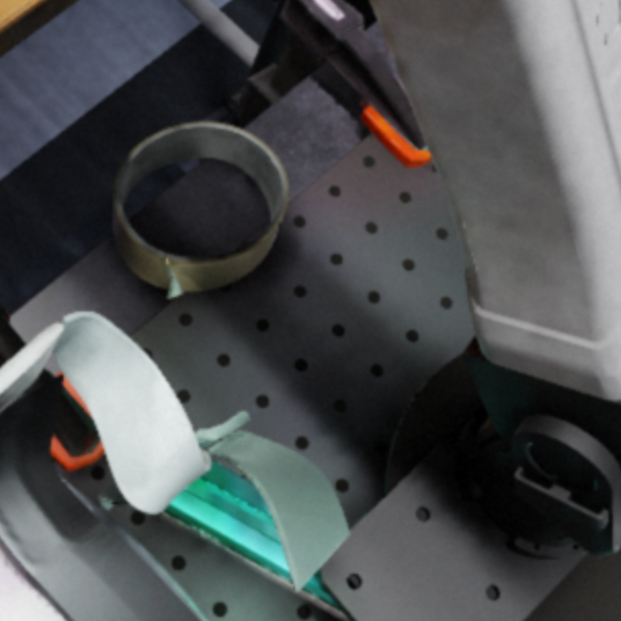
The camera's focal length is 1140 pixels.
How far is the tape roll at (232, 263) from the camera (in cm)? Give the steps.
Actual size: about 8.3 cm
Edge pixels: (113, 224), (288, 186)
Size in pixels = sqrt((288 - 113)^2 + (224 - 186)^2) = 179 px
Distance from the camera = focal length * actual size / size in pixels = 1140 * 8.3 / 179 = 52.9 cm
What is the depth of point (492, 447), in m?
0.451
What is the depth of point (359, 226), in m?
0.557
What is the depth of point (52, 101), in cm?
152.1
